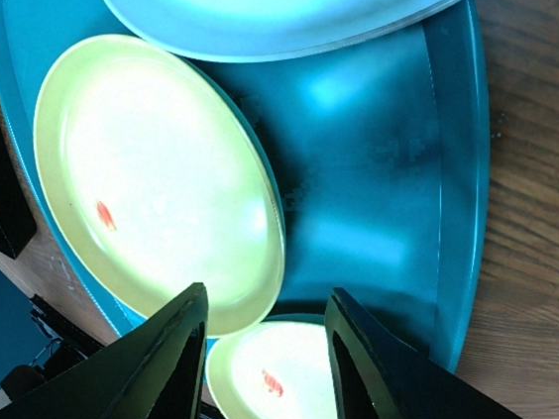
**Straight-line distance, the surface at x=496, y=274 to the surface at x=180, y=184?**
It comes to 16.3 cm.

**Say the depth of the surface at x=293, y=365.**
Maybe 18.4 cm.

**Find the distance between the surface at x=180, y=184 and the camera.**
14.8 cm, roughly.

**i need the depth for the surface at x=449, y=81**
Roughly 8.3 cm.

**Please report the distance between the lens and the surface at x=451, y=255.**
Estimated at 11.2 cm.

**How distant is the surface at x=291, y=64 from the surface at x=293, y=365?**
Approximately 17.6 cm.

